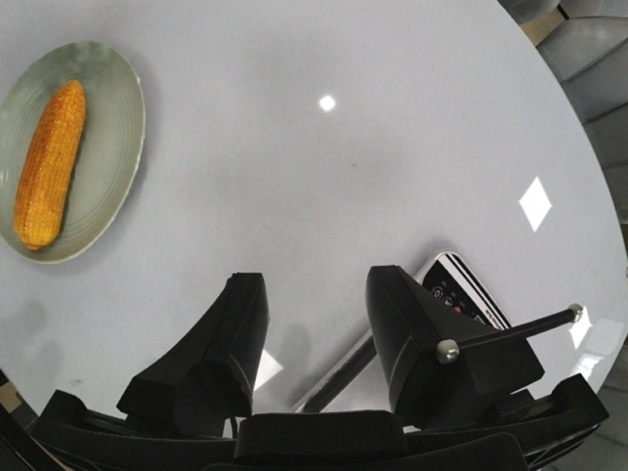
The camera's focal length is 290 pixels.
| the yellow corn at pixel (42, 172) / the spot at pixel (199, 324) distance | 18.3cm |
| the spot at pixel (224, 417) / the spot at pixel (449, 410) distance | 7.1cm |
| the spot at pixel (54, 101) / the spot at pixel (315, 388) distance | 30.1cm |
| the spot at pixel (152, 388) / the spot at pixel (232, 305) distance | 4.3cm |
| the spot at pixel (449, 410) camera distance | 6.3cm |
